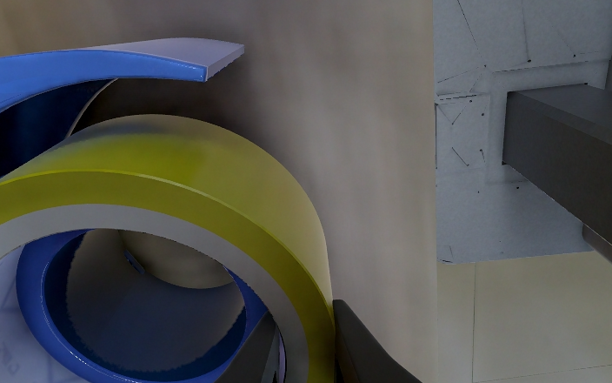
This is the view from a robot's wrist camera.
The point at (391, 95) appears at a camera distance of 0.139 metres.
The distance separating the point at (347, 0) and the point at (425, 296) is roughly 0.119 metres.
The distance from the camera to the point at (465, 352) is 1.173 metres.
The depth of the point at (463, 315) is 1.120 metres.
